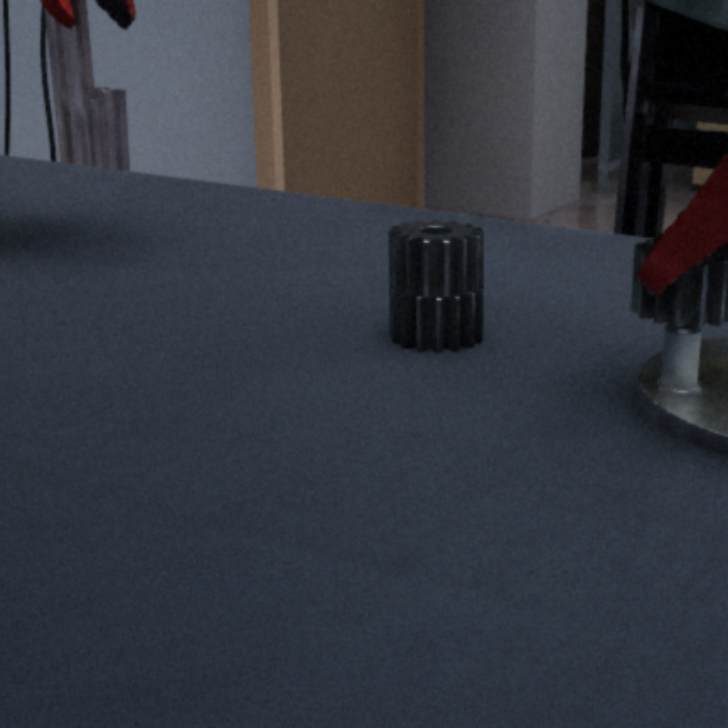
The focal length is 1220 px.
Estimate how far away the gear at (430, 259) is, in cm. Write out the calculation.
True size ≈ 4.2 cm
Edges: (389, 259), (483, 259)
Apparent size = 483 - 389 = 94 px
Distance = focal length * true size / apparent size = 1220 * 4.2 / 94 = 54.5 cm
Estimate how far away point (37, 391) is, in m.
0.481
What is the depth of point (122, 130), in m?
1.610
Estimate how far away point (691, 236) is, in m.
0.437
